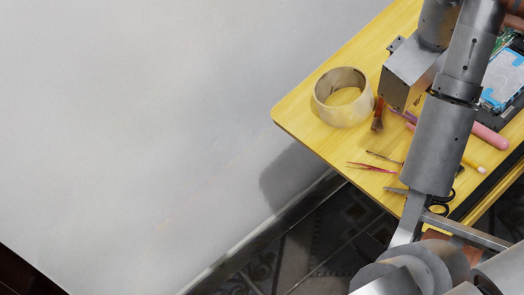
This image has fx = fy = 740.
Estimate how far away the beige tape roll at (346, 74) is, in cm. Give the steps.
Real size: about 10.0 cm
Edge pixels: (334, 67), (353, 126)
Apparent size = sqrt((353 - 334)^2 + (126 - 67)^2) = 62 px
Distance = focal length * real size / apparent size = 740 * 10.0 / 62 = 119.4 cm
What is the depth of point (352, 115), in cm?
114.6
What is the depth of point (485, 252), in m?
0.796
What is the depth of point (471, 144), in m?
1.108
